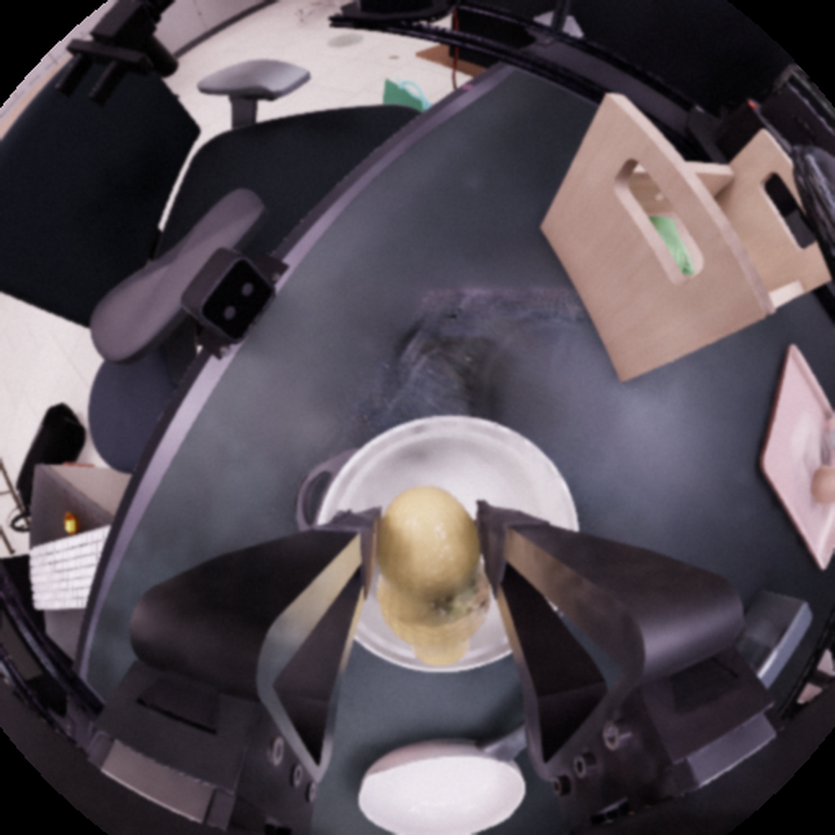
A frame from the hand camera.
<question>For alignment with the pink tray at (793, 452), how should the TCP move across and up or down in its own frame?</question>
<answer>35.9 cm to the right and 3.5 cm down</answer>
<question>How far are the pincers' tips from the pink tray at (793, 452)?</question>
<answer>~37.2 cm</answer>
